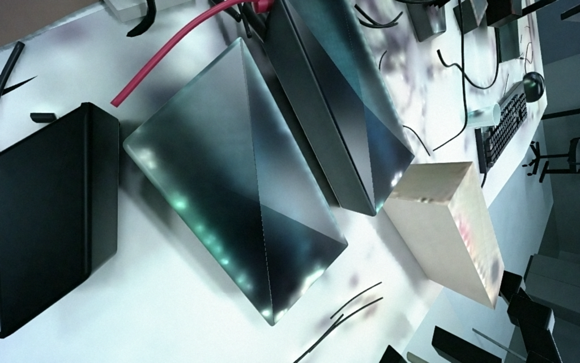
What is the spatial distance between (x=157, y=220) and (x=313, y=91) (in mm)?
205

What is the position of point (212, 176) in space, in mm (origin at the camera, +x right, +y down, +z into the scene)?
(-60, -4, 132)

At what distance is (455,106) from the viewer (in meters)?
0.421

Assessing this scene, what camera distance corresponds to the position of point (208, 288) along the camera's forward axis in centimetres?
19.2

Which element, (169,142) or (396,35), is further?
(396,35)

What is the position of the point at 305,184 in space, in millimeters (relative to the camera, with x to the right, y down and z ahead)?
(16, 3, 171)

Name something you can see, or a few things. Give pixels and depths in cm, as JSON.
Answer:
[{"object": "small cup", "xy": [475, 120], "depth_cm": 42.7}, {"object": "long beige carton", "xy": [452, 204], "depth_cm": 21.9}, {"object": "keyboard", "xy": [515, 98], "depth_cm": 54.6}, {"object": "large black box", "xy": [356, 159], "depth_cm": 19.5}]

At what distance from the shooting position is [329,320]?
0.888ft

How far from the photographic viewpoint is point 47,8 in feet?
0.433

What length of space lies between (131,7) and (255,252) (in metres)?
0.237

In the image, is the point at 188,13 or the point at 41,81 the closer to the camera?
the point at 41,81

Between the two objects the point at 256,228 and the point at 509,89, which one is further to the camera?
the point at 509,89

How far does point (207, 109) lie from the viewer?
0.131 m

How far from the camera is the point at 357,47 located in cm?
18.4

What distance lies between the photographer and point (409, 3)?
0.837ft

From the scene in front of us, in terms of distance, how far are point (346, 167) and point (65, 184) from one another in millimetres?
234

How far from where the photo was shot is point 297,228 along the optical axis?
16.6 centimetres

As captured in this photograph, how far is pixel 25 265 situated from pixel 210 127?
14.0cm
